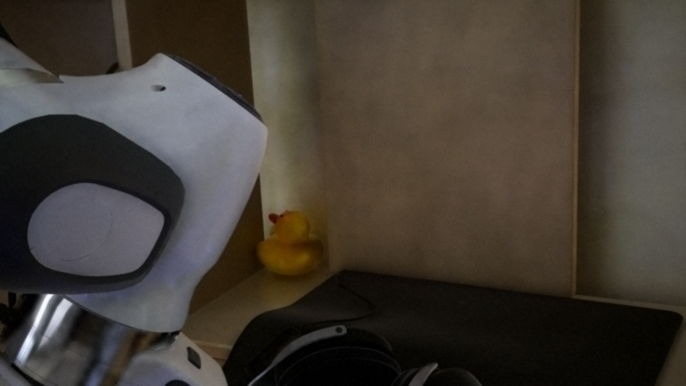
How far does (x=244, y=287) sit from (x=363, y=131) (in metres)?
0.237

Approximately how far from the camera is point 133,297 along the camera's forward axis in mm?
482

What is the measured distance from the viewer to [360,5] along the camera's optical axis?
106.4 cm

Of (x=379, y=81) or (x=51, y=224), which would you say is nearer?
(x=51, y=224)

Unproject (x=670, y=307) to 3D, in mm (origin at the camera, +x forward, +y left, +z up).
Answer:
(1008, -350, -123)

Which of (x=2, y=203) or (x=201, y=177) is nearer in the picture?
(x=2, y=203)

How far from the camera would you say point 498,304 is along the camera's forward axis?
1.030 meters

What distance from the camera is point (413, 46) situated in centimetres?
104.9

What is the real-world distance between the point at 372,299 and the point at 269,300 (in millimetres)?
121

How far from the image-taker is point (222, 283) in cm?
111.7

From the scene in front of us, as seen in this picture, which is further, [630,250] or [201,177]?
[630,250]

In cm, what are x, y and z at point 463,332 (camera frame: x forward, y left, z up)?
(96.4, -12.3, -14.2)

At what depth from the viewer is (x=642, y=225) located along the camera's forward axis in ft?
3.422

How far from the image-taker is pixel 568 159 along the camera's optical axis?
100.5 cm

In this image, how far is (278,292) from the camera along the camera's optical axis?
3.659ft

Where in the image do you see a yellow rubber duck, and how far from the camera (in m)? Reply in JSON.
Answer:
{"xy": [299, 254], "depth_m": 1.145}

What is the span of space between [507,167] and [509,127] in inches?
1.78

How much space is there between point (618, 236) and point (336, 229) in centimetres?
33.0
